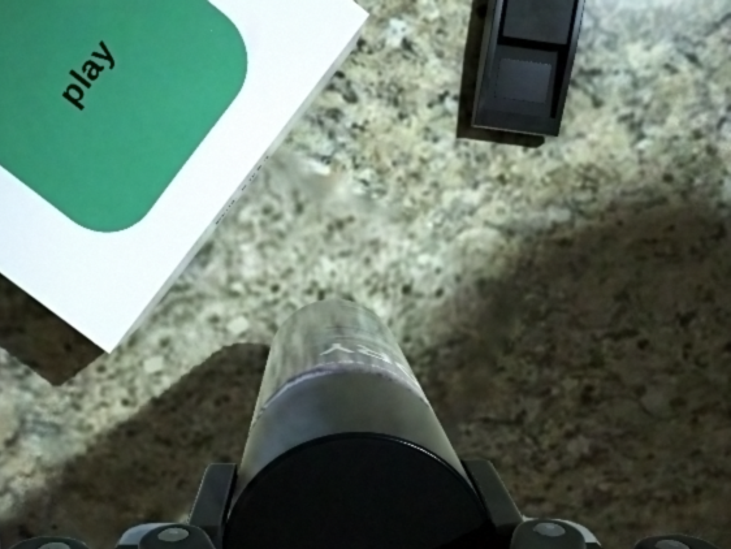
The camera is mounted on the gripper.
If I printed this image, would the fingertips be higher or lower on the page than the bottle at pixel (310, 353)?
In the image, the fingertips appear lower than the bottle at pixel (310, 353).
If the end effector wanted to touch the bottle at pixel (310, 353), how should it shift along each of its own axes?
Go 0.009 m left, 0.026 m up and 0.041 m forward.
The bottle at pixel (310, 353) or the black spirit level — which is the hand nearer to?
I'd say the bottle.
